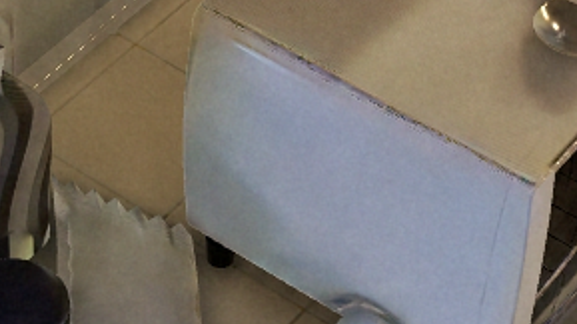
[request] i need the depth for the point at (484, 75)
(in m)
[reply] It's about 1.31 meters away.
[request] Compute the depth of the point at (510, 297) in camera coordinates. (in m)
[reply] 1.31 meters.
[request] At what distance from the camera does the point at (454, 269) appear, in m?
[reply] I'd say 1.33 meters.
